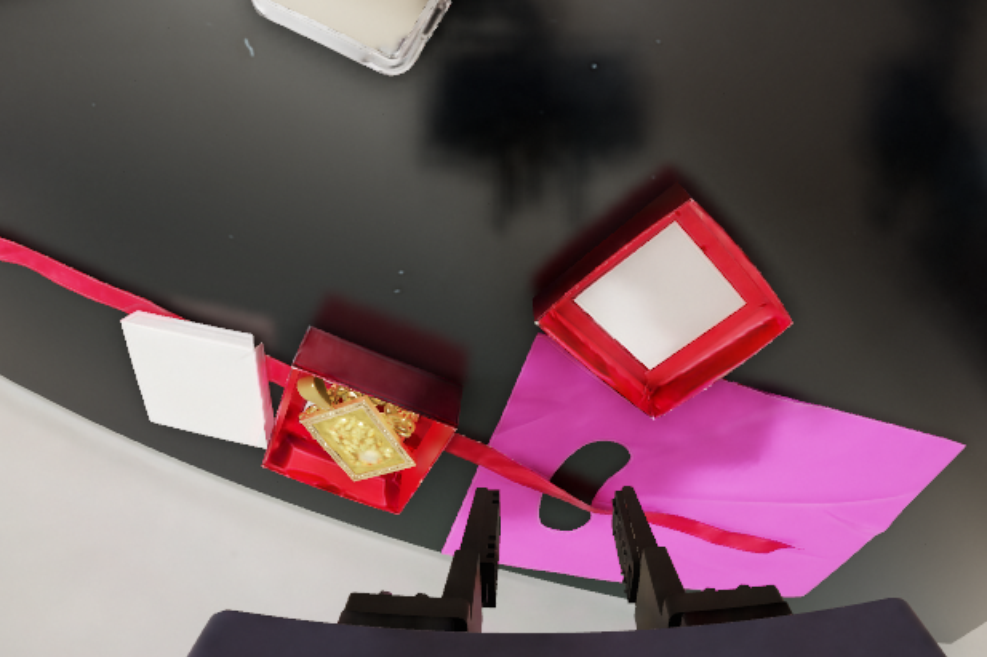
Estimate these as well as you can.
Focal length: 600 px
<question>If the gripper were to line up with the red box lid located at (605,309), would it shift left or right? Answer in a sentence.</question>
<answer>I'm going with right.</answer>
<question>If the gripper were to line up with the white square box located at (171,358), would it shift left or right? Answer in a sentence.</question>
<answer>I'm going with left.</answer>
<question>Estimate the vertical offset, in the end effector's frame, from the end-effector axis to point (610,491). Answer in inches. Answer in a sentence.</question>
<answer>Go 3.0in down.</answer>
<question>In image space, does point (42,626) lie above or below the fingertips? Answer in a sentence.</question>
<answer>Point (42,626) appears below the fingertips in the photo.</answer>
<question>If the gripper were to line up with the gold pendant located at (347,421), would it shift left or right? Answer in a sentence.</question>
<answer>I'm going with left.</answer>
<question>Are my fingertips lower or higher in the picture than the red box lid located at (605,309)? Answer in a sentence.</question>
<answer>In the picture, the fingertips appear lower than the red box lid located at (605,309).</answer>
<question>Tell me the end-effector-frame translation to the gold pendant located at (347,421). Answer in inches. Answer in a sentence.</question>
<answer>Shift 3.6in left, 0.4in down and 3.4in forward.</answer>
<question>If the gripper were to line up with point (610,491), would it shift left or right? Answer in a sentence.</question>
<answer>I'm going with right.</answer>
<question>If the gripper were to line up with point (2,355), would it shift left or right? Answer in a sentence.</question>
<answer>I'm going with left.</answer>
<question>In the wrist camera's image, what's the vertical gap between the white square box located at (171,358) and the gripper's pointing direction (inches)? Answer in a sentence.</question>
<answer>Jog 0.8in up.</answer>
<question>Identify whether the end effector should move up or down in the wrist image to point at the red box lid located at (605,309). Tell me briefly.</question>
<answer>Looks like up.</answer>
